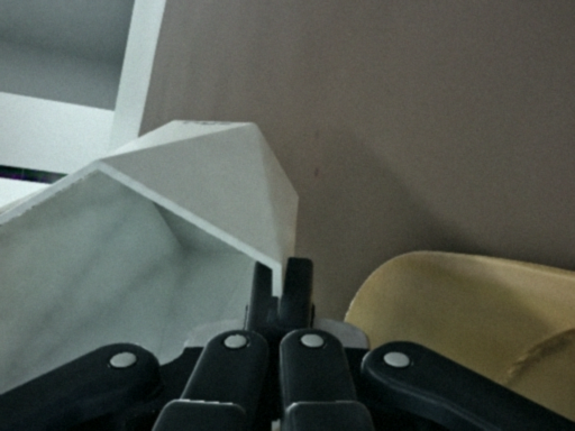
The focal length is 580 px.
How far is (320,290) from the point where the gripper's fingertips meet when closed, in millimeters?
178

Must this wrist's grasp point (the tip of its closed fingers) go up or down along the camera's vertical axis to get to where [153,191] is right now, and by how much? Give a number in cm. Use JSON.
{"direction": "up", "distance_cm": 2.6}

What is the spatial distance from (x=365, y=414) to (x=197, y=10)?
614 millimetres

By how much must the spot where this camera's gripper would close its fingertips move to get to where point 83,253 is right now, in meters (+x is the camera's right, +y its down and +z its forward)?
(-0.064, -0.008, 0.037)

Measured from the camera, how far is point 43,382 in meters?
0.095

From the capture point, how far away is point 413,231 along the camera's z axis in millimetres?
257

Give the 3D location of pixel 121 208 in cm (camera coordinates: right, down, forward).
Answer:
(-6.1, -0.3, 21.5)

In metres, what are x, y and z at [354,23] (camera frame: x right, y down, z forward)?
(0.037, -0.106, 0.319)

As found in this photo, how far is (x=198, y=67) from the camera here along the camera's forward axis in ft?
1.963

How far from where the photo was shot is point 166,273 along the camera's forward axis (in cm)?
22.4

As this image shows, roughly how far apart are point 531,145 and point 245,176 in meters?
0.106

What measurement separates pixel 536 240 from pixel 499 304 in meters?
0.027

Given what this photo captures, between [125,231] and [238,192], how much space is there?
8.3 cm

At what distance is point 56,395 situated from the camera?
0.299ft

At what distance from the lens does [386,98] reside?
0.940ft

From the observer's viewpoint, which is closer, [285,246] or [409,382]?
[409,382]

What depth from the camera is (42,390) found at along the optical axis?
0.093m

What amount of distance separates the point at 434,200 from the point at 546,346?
3.44 inches

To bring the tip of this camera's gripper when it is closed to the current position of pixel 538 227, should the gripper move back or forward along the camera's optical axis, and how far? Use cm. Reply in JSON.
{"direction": "forward", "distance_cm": 4.4}

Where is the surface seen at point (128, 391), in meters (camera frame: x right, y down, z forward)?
(-0.026, 0.029, 0.095)

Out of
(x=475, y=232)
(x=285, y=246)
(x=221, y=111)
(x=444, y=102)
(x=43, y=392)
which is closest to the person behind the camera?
(x=43, y=392)

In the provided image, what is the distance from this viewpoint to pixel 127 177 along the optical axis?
0.120m

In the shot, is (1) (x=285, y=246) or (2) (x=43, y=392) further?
(1) (x=285, y=246)

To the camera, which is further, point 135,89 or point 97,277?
point 135,89

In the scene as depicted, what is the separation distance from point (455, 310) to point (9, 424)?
0.156 meters

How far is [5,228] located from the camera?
5.80 inches

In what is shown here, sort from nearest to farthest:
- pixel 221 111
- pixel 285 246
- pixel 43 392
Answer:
pixel 43 392, pixel 285 246, pixel 221 111
